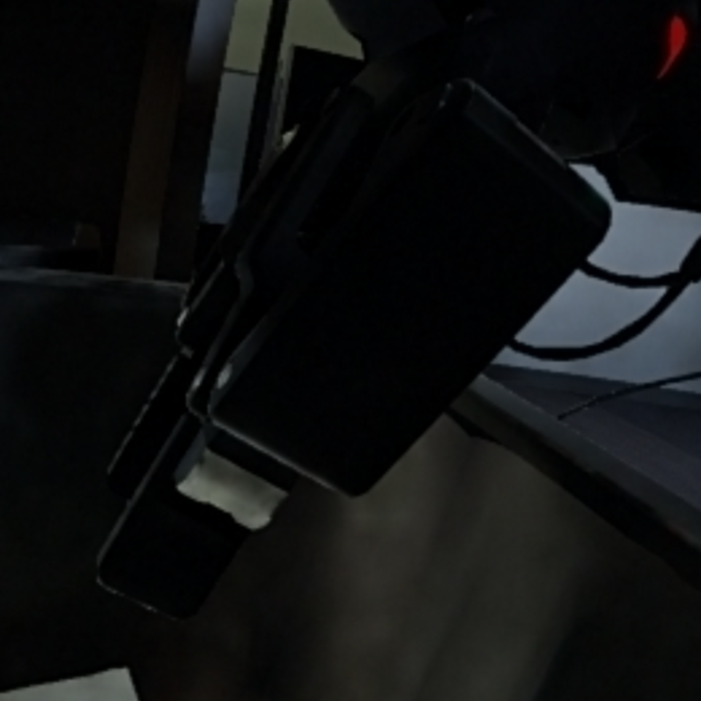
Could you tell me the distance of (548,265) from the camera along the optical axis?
95 millimetres

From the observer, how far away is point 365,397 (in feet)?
0.337

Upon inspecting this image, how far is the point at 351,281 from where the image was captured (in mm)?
95

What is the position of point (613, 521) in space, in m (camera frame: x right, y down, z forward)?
(0.053, 0.033, 0.140)

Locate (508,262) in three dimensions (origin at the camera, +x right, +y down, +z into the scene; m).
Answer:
(0.020, -0.011, 0.095)

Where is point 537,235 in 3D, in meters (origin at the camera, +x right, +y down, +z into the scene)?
(0.024, -0.015, 0.093)

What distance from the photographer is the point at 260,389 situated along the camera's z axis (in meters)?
0.101

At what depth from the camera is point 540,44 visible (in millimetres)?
118

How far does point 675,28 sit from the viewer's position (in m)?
0.134

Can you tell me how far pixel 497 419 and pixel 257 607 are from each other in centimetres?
13.3

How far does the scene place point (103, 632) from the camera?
0.924 ft

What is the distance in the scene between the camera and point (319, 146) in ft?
0.424

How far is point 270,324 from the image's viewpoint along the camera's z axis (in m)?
0.101

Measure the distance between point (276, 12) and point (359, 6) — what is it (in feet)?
0.903
